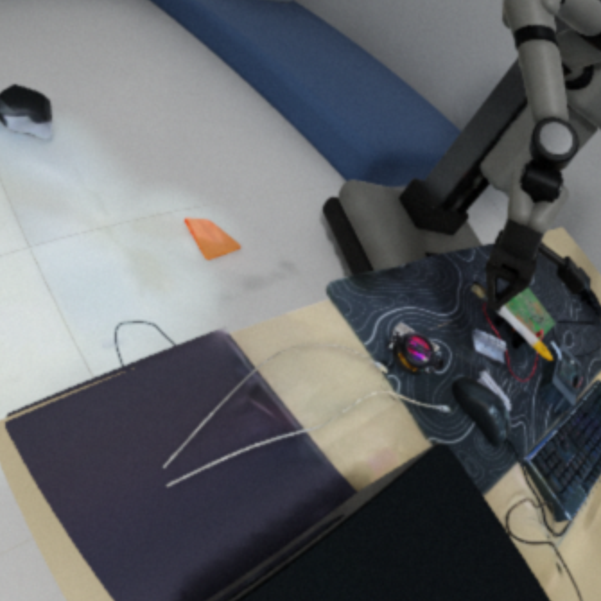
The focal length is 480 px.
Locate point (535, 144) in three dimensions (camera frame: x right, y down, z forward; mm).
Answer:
(307, -215, 566)

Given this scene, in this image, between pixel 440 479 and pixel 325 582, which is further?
pixel 440 479

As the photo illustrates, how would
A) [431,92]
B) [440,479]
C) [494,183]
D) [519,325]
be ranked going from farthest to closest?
[431,92] > [494,183] > [519,325] > [440,479]

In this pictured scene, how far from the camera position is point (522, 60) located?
57.5cm

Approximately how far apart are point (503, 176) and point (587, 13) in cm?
46.3

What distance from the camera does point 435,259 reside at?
951mm

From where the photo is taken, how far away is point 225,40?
1.905 meters

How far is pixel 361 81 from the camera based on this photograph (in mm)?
2022

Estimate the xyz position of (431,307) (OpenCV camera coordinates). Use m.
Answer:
(0.233, 0.009, 0.842)

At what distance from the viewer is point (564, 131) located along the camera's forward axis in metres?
0.546

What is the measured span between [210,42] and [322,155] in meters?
0.844

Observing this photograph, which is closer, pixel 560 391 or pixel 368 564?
pixel 368 564

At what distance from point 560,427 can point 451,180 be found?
70.4 cm

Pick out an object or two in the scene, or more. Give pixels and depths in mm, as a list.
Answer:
- black computer mouse (485, 409): 693 mm
- black keyboard (583, 436): 784 mm

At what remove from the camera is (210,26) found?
6.378 feet

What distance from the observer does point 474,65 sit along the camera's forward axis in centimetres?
210.3

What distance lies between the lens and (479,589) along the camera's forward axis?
0.363 m

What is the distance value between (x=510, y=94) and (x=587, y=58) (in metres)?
0.292
